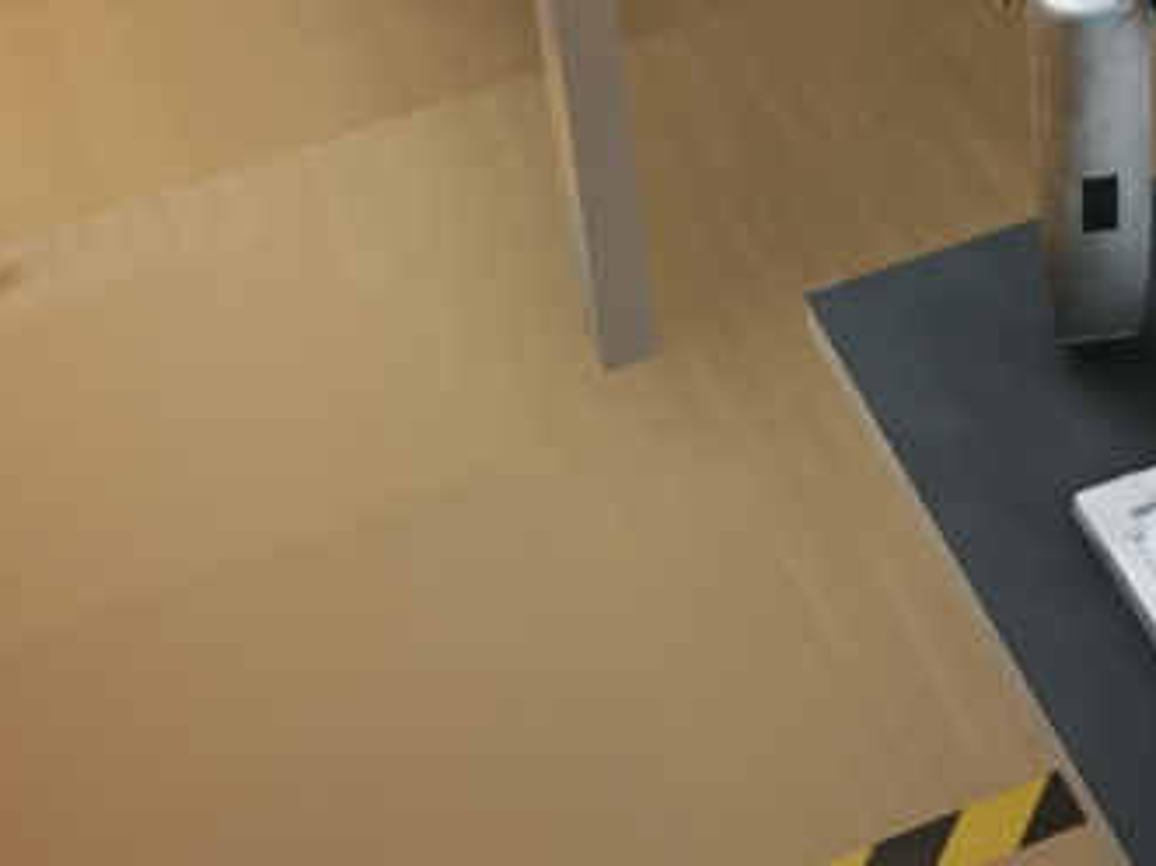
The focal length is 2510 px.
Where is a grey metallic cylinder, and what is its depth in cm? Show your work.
Position in the image: (1101, 277)
Edges: (1033, 143), (1151, 143)
Span in the image = 1151 - 1033 = 118 px
True span ~ 5.0 cm
Depth = focal length * true span / span in the image = 2510 * 5.0 / 118 = 106.4 cm
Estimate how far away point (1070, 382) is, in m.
1.161
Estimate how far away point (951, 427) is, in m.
1.145
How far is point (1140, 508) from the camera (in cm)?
109.0
